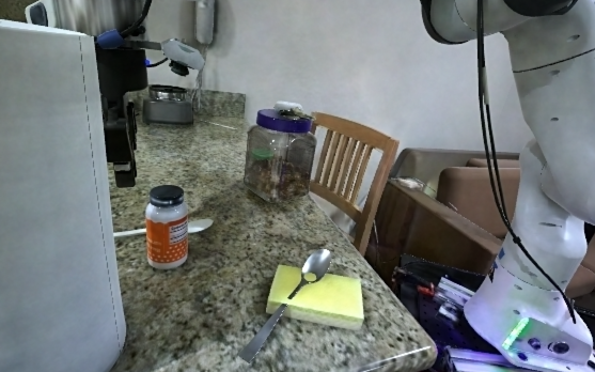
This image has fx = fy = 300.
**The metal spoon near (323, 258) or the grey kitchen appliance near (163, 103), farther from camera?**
grey kitchen appliance

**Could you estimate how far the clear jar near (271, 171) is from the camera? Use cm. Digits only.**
60.2

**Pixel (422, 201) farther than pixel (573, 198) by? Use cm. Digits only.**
106.6

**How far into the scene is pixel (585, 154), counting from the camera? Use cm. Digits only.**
40.7

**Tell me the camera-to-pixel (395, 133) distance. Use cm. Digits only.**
169.2

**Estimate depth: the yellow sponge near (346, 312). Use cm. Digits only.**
35.9

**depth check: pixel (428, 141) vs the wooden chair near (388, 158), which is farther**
pixel (428, 141)

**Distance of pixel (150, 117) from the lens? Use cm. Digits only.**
101.3

